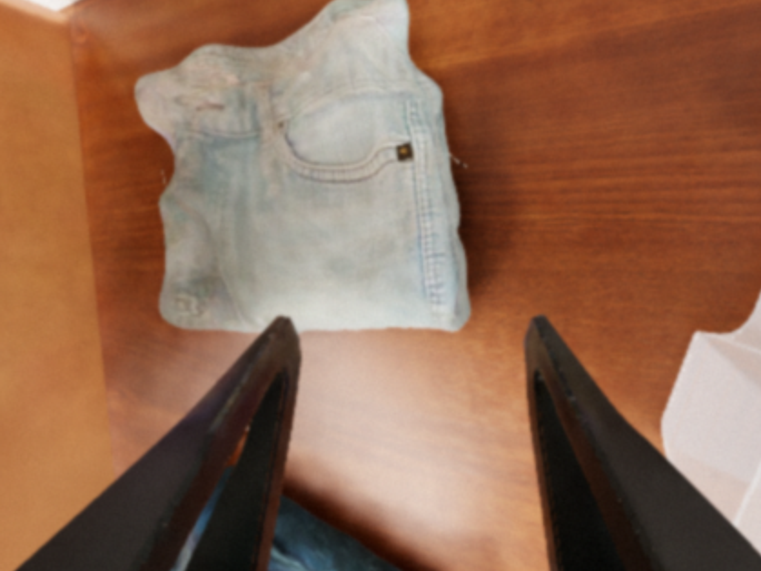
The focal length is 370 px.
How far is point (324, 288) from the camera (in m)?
0.229
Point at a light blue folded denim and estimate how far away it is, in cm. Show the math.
Position in the image: (284, 195)
Endpoints: (285, 38), (319, 328)
Apparent size = sqrt((319 - 285)^2 + (328 - 38)^2) = 292 px
Actual size ≈ 19.1 cm
Distance = focal length * actual size / apparent size = 370 * 19.1 / 292 = 24.2 cm
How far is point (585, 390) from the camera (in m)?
0.081
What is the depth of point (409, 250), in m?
0.201
